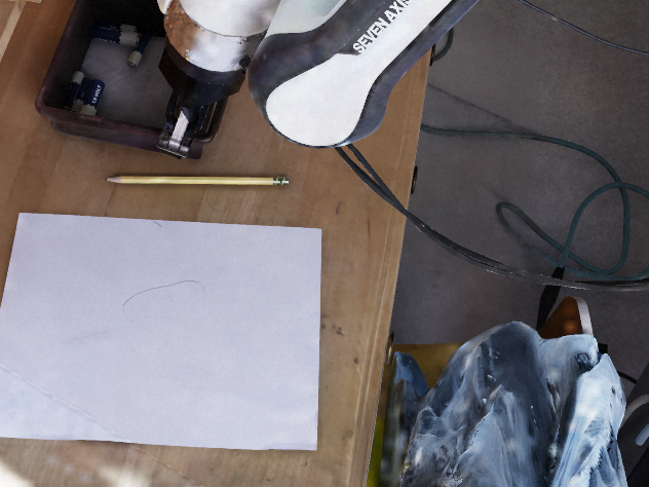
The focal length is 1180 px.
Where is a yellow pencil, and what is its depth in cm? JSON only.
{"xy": [143, 180], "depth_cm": 111.1}
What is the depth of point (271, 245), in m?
1.082
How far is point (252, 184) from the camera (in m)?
1.121
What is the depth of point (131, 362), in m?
1.007
